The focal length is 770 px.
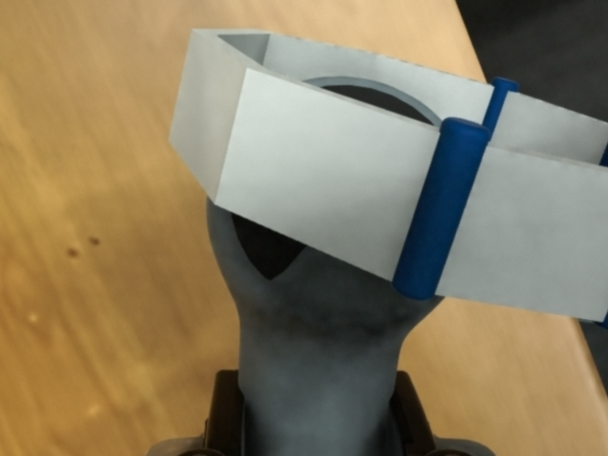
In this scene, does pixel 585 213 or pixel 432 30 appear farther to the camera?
pixel 432 30

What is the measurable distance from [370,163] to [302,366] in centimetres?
6.7

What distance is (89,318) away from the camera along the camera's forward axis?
264 millimetres

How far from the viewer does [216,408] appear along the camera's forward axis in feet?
0.528

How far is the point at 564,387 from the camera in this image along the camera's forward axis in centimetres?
29.0

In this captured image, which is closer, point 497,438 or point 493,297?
point 493,297

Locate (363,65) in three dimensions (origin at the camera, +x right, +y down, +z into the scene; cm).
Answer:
(1.3, -3.6, 17.2)

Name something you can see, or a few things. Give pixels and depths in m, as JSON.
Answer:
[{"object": "white angular gadget", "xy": [280, 136], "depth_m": 0.103}]

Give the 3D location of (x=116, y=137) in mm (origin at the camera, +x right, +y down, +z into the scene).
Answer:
(-63, -31, 255)

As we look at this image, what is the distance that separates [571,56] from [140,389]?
2.976ft

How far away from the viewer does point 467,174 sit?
9.3 cm

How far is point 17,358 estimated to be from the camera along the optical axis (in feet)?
0.862

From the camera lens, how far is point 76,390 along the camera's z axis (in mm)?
267

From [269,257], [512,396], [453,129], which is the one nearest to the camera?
[453,129]

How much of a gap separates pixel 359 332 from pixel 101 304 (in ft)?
0.477

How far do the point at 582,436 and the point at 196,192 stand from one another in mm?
170

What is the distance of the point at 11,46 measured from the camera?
0.247 meters

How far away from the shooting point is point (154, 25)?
251 mm
